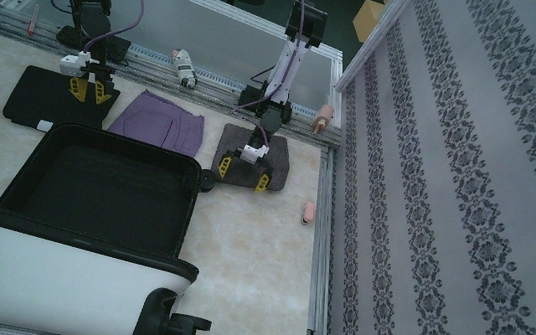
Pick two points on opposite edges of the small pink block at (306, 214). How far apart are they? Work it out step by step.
Actual size ≈ 7.2 cm
Edges: (305, 225), (309, 202)
Size in the image = √((309 - 305)² + (225 - 202)²) = 23 px
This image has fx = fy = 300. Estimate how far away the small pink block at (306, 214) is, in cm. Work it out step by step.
Distance from the camera = focal length × actual size / size in the image = 300 × 7.2 / 23 = 93.9 cm
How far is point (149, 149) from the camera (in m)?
0.780
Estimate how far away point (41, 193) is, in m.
0.713
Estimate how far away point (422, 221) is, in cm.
62.3
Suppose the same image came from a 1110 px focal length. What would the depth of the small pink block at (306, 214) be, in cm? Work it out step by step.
Distance from the camera = focal length × actual size / size in the image = 1110 × 7.2 / 23 = 347.5 cm
